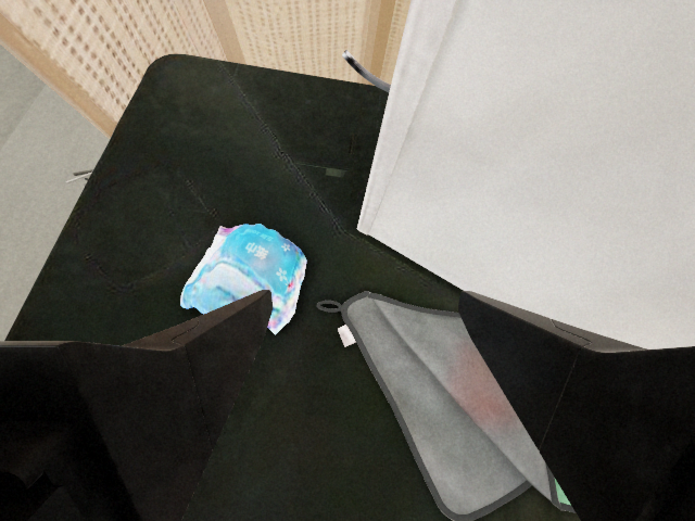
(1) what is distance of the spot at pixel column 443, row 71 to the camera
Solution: 4.6 in
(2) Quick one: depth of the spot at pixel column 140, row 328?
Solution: 11.9 in
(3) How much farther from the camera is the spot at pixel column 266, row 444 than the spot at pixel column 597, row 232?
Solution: 5.1 in
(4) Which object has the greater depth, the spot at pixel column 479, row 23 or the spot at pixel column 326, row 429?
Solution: the spot at pixel column 326, row 429
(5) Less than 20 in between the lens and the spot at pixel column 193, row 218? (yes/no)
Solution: yes
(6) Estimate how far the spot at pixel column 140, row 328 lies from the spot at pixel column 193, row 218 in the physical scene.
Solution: 6.3 in
